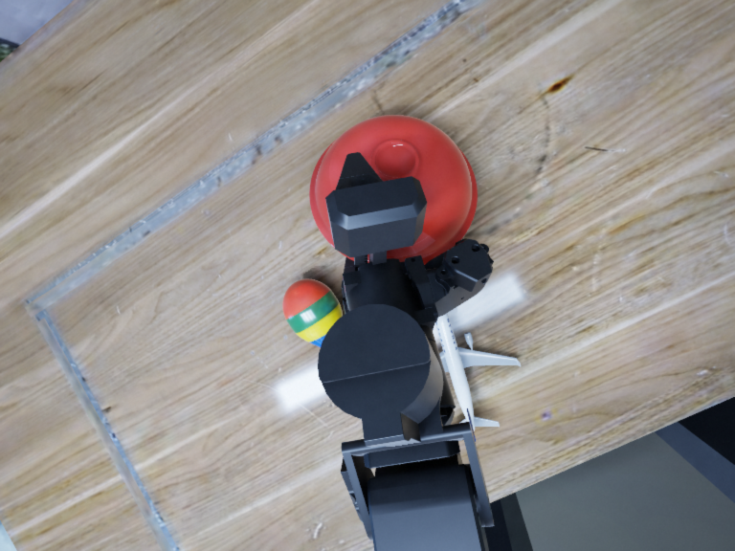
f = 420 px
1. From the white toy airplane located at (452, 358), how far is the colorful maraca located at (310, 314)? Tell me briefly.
About 151 mm, straight-line.
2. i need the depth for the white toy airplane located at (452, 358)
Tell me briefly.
The depth is 436 mm.
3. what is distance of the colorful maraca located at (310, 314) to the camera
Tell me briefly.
It's about 423 mm away.
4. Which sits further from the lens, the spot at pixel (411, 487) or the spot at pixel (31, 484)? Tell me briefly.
I think the spot at pixel (31, 484).
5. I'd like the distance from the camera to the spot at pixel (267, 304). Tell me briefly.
Close to 490 mm.
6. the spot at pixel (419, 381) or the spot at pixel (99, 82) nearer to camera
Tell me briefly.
The spot at pixel (419, 381).
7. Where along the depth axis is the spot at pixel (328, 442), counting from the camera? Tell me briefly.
That's 491 mm.
